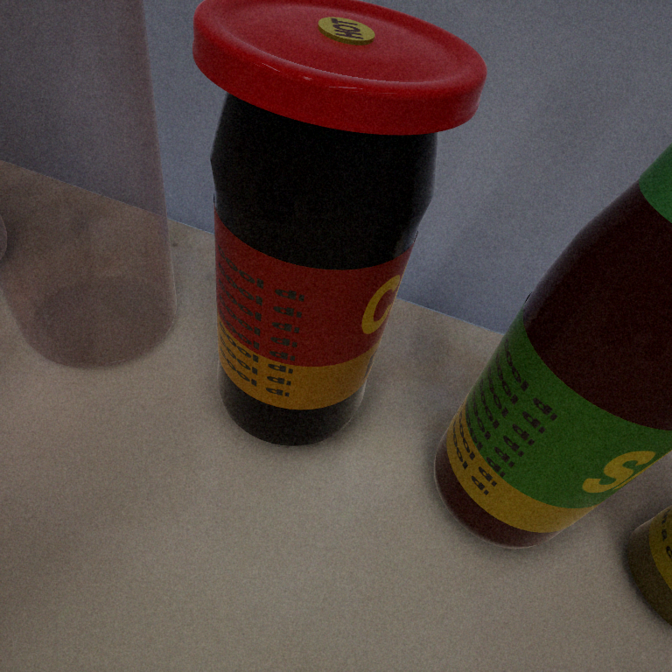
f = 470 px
Q1. Depth of point [106, 467] from the viewer? Tell me briefly.
A1. I'd say 6.6 inches.

Q2. how far is it point [106, 467] to point [85, 588]
Tell me briefly.
A2. Just about 1.5 inches.

Q3. At what distance from the camera does point [330, 420] appear? Tell me briefly.
A3. Somewhere near 6.9 inches.

Q4. Camera-wise, point [414, 101] or point [647, 120], which is closer? Tell me briefly.
A4. It looks like point [414, 101] is nearer.

Q5. the depth at point [470, 131]? Tell me briefly.
A5. It's roughly 8.6 inches from the lens.

Q6. If you measured from the camera, would point [85, 588] or point [514, 260] be closer? Tell me briefly.
A6. Point [85, 588] is in front.

Q7. Judging from the image, how far is point [514, 260] from point [330, 420]? Tell me briefly.
A7. Straight line: 5.7 inches.

